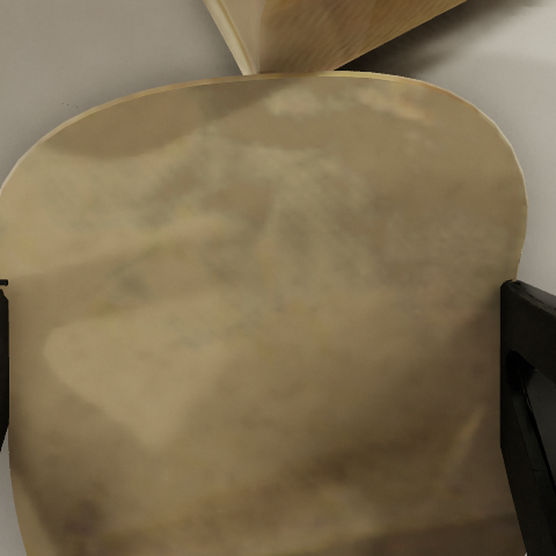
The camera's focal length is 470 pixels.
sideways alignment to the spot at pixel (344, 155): 1.7 cm to the right
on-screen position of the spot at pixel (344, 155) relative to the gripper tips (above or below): Above
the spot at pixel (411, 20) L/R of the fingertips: Right
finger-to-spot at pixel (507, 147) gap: 5.5 cm
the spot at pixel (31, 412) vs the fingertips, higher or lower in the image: Lower
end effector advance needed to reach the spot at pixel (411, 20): 4.4 cm
